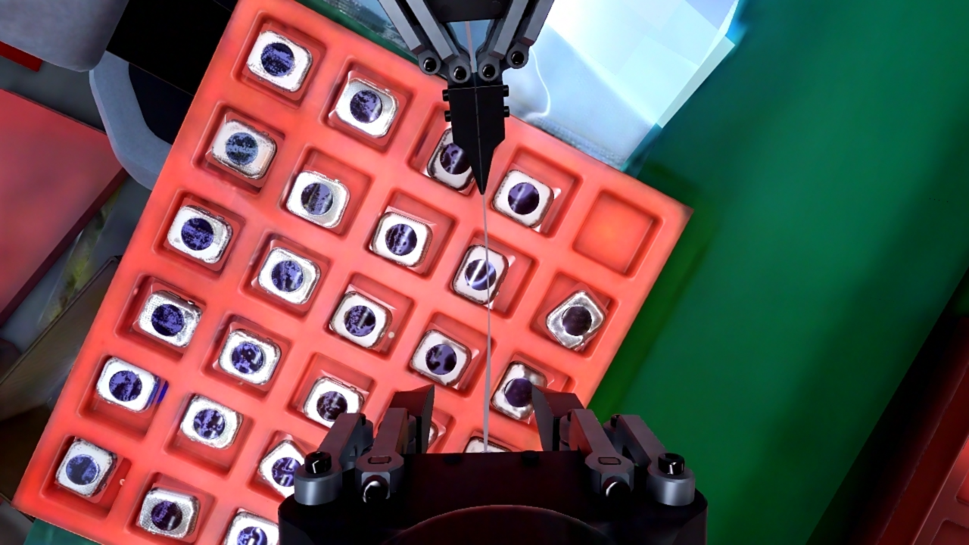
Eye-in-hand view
**Question:** Need to align with the translucent sheet at 673,58: what's my horizontal and vertical correction?
[A] left: 165 mm and up: 213 mm
[B] right: 165 mm and up: 213 mm
[C] left: 165 mm and down: 213 mm
[D] right: 165 mm and down: 213 mm
**Answer:** [B]

**Question:** Are my finger tips less than 140 mm off from the watch at 245,344?
[A] No
[B] Yes
**Answer:** [A]

**Question:** gap between jaw tips and the red tray at 73,415?
[A] 397 mm
[B] 848 mm
[C] 185 mm
**Answer:** [A]

**Question:** move needed by the fingertips to reach the pale pink strip at 487,393, gripper frame
[A] right: 4 mm, down: 21 mm and forward: 64 mm
[B] right: 4 mm, up: 21 mm and forward: 64 mm
**Answer:** [A]

**Question:** How far in front of the end effector tip, along its axis, is the point at 663,351?
[A] 237 mm
[B] 32 mm
[C] 121 mm
[D] 62 mm
**Answer:** [A]

**Question:** Is the point at 584,338 left or right of the robot hand?
[A] right
[B] left
**Answer:** [A]

**Question:** The point at 635,132: nearer than 130 mm to the end effector's fingertips?
[A] No
[B] Yes
**Answer:** [A]

**Question:** quick check: the point at 663,351 left or right of the tool tip
[A] left
[B] right
**Answer:** [B]

